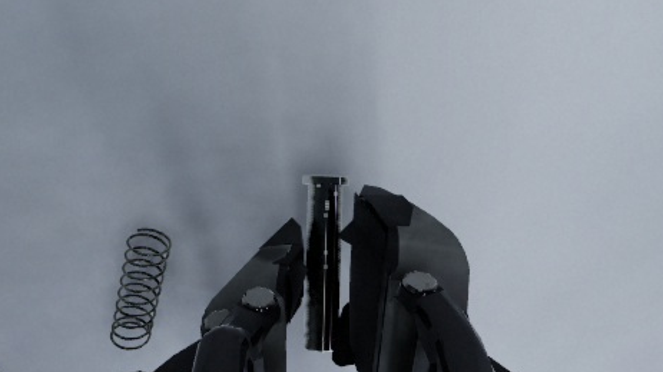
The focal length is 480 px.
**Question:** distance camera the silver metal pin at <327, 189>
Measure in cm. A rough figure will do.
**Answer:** 16

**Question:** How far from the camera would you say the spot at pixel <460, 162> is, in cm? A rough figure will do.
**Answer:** 20

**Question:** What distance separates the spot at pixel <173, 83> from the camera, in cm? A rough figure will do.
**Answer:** 16

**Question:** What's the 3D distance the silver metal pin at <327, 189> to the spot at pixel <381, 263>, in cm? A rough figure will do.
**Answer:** 4

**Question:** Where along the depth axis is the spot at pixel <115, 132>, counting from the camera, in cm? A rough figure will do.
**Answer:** 16

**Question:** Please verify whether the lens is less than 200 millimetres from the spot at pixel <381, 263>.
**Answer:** Yes.

